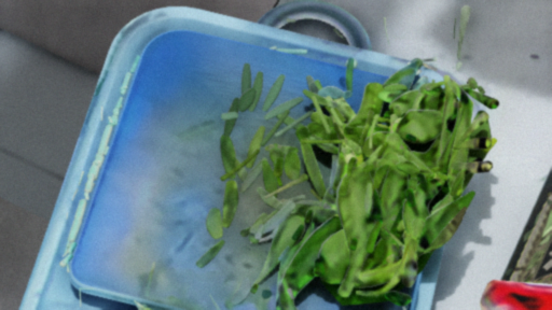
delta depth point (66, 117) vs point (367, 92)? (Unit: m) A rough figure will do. That's about 0.97 m.
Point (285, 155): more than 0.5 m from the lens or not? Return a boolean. true
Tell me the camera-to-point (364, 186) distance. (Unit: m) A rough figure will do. The camera is 0.91 m from point (364, 186).
